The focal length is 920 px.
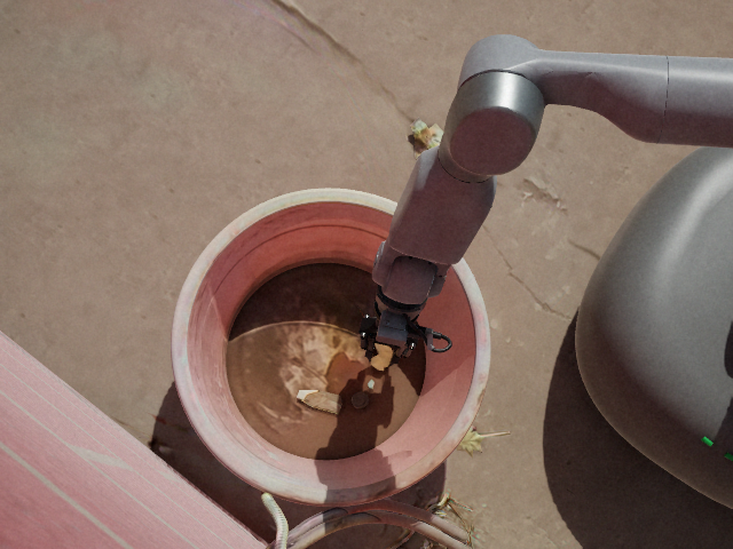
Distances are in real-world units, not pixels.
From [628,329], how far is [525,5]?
2.379 ft

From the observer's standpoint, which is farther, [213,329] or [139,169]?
[139,169]

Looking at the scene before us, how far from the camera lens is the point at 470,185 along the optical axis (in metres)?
1.04

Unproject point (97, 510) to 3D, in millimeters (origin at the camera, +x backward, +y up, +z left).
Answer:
(-473, -121, 138)

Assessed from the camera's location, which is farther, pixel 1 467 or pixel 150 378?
pixel 150 378

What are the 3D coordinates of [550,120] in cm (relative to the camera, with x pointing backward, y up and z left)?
(-169.3, 28.3, -33.8)

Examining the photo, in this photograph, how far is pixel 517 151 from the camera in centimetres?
94.0

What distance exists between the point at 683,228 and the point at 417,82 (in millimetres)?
567

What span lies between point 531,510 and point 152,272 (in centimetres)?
74.2

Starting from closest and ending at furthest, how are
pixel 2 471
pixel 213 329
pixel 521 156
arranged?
pixel 2 471 → pixel 521 156 → pixel 213 329

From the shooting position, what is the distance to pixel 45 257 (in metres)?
1.55

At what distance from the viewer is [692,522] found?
1.51 m

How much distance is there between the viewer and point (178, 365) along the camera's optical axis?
4.360ft

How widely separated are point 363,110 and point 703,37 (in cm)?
67.6

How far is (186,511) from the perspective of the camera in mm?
856

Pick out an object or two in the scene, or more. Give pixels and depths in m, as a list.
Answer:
- flat angular scrap [317,397]: 1.503 m

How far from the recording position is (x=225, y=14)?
5.556 feet

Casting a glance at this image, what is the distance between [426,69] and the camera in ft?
5.58
